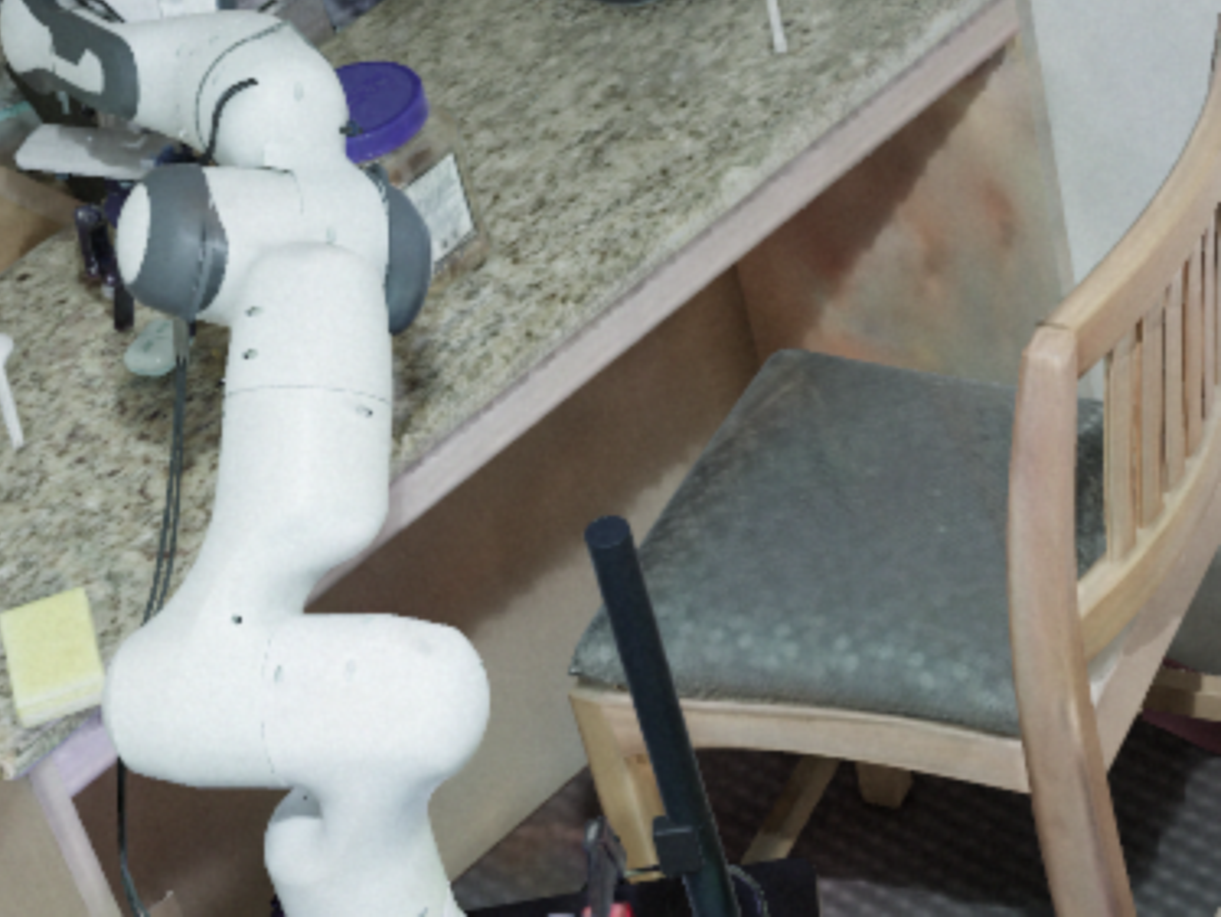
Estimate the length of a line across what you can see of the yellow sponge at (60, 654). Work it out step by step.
Physical size ≈ 7.0 cm
Edges: (6, 667), (97, 647)
Size in pixels = √((97 − 6)² + (667 − 647)²) = 93 px
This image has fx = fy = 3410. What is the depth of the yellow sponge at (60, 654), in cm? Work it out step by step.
Distance from the camera = focal length × physical size / size in pixels = 3410 × 7.0 / 93 = 256.7 cm
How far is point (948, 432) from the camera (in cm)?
300.9
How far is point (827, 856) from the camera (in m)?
3.534
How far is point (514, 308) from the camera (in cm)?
276.1
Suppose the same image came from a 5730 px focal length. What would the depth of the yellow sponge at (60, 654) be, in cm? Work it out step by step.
Distance from the camera = focal length × physical size / size in pixels = 5730 × 7.0 / 93 = 431.3 cm
